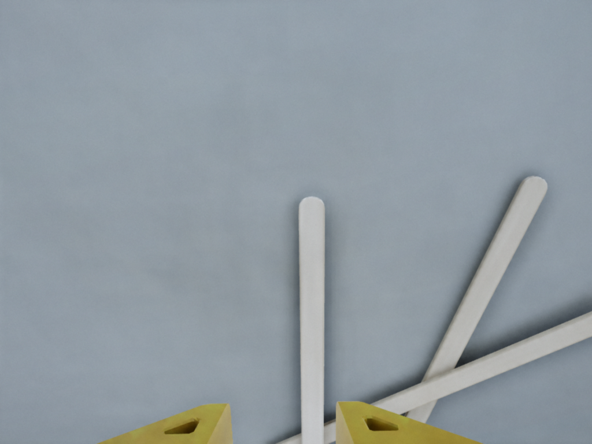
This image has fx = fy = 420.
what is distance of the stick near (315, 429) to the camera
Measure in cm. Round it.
About 12 cm
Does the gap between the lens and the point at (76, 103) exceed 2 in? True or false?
True
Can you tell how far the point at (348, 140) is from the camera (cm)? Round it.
About 10 cm
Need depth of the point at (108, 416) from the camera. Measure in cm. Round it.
About 13 cm
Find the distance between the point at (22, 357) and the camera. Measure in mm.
About 121 mm
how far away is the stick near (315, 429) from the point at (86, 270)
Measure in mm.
About 78 mm
